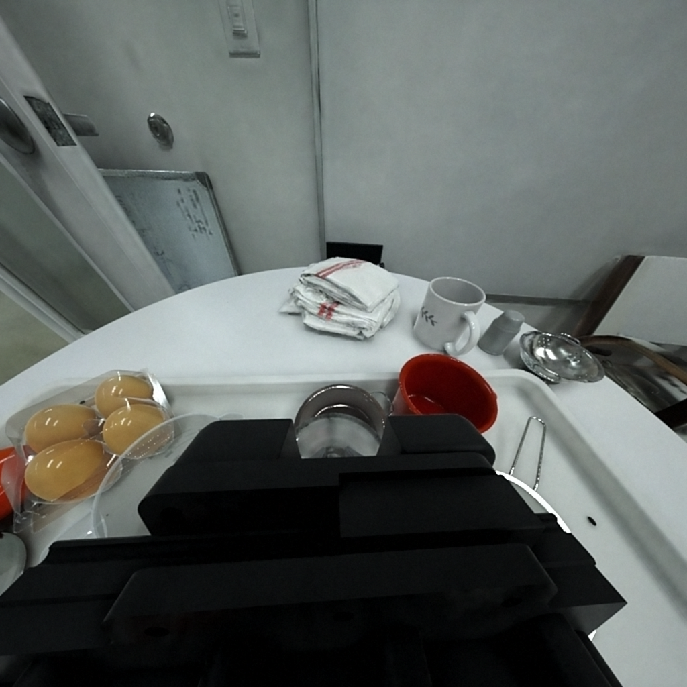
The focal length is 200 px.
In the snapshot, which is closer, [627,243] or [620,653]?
[620,653]

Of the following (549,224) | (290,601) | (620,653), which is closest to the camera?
(290,601)

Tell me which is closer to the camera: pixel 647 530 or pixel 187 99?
pixel 647 530

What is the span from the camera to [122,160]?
60.6cm

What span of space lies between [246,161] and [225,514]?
83.0cm

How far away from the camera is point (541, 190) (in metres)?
0.569

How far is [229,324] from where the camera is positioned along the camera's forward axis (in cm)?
38.4

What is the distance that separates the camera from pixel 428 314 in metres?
0.321

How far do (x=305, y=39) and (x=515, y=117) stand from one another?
0.512 metres

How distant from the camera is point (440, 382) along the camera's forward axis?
0.248m

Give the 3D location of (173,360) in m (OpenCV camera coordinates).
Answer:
(-0.271, 0.027, 0.319)

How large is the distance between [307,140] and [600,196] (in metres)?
0.840

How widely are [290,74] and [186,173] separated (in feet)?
1.311

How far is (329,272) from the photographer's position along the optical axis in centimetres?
36.3

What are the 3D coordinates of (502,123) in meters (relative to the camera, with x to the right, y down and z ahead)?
(0.389, -0.538, 0.488)

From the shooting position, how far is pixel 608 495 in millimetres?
197

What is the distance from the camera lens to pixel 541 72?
1.421 ft
